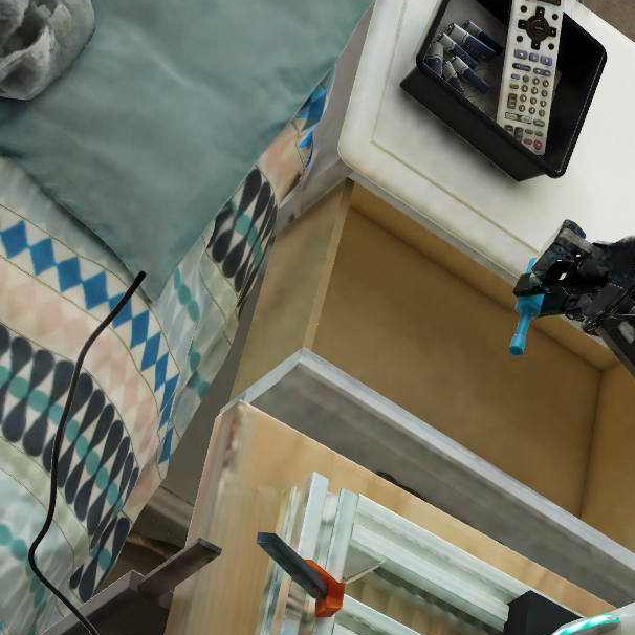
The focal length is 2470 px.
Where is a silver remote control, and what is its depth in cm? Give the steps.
Pixel: (525, 51)
Edges: (504, 46), (557, 53)
Size in the image = √((557 − 504)² + (53 − 46)²) = 53 px
Real size ≈ 5.0 cm
Depth = focal length × real size / size in the image = 2470 × 5.0 / 53 = 233.0 cm
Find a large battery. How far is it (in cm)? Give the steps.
Pixel: (475, 46)
Edges: (446, 27), (492, 58)
Size in the image = √((492 − 446)² + (58 − 27)²) = 55 px
Real size ≈ 5.1 cm
Depth = focal length × real size / size in the image = 2470 × 5.1 / 55 = 229.0 cm
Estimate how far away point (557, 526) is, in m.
2.109
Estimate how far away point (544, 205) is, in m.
2.201
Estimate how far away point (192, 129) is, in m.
1.971
